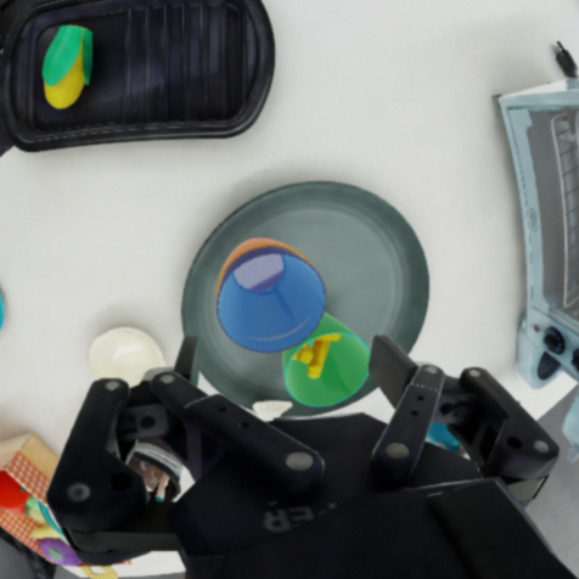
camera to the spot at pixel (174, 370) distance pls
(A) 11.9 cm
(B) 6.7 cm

(A) 11.9 cm

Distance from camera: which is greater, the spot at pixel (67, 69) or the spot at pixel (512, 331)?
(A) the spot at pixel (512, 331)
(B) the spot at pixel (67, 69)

(A) the spot at pixel (512, 331)

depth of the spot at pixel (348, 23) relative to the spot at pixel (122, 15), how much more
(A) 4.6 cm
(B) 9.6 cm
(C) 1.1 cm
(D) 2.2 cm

(A) 4.6 cm

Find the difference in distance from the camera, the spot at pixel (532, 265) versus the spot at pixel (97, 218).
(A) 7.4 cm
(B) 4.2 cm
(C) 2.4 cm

(A) 7.4 cm

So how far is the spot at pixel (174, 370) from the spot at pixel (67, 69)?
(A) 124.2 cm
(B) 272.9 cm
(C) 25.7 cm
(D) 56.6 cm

(C) 25.7 cm

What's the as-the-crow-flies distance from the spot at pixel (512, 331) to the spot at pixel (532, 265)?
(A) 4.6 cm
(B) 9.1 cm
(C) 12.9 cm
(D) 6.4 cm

(C) 12.9 cm

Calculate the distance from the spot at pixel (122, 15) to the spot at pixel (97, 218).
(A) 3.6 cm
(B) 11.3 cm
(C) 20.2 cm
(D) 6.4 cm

(C) 20.2 cm

